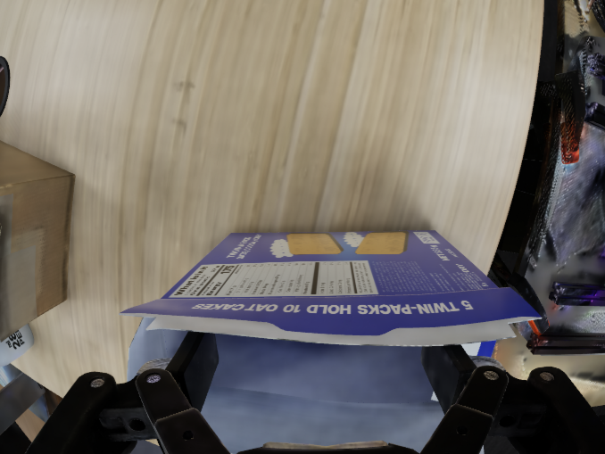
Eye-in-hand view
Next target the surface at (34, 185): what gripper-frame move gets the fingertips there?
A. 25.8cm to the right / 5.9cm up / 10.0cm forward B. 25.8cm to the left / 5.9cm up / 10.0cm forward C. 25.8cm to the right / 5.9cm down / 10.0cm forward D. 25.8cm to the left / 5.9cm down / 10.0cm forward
B. 25.8cm to the left / 5.9cm up / 10.0cm forward
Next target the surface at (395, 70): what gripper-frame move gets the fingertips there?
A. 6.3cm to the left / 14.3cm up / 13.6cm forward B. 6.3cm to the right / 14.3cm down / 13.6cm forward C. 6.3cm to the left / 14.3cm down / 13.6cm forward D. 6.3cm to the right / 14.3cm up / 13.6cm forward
D. 6.3cm to the right / 14.3cm up / 13.6cm forward
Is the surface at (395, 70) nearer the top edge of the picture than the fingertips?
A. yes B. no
A. yes
